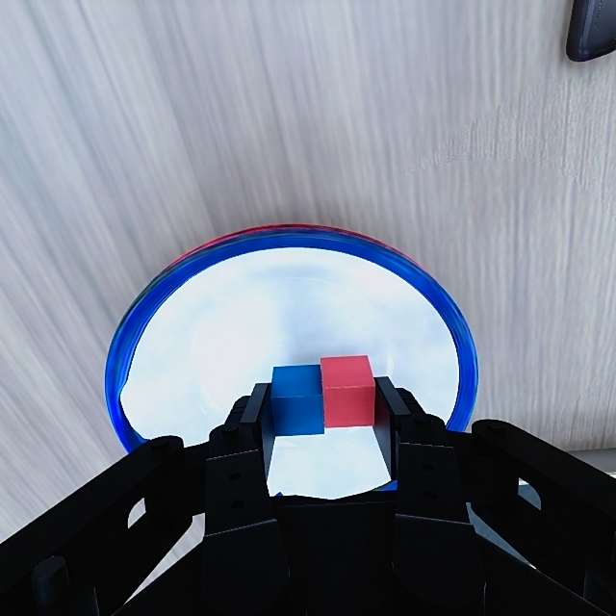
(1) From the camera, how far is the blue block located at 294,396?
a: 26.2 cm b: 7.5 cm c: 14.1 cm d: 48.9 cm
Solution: c
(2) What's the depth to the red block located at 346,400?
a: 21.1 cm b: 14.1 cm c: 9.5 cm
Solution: b
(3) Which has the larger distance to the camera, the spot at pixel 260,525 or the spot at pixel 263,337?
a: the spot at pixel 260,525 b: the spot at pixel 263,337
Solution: b
